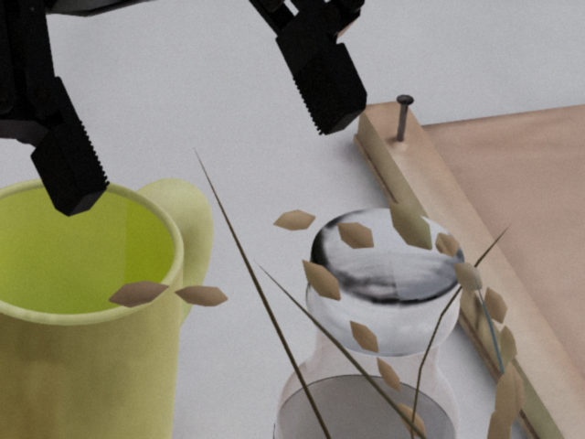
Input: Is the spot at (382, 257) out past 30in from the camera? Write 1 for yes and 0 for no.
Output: 0
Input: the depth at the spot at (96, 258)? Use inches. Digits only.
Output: 31.0
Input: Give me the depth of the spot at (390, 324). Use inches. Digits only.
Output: 22.9
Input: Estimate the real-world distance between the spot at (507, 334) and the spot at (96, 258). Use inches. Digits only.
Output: 20.8
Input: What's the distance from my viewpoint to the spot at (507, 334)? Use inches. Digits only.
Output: 10.6
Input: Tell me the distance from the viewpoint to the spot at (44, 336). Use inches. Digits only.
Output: 28.1
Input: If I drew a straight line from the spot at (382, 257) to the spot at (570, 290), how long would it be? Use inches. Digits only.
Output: 12.3
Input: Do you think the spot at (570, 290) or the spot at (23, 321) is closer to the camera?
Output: spot at (23, 321)
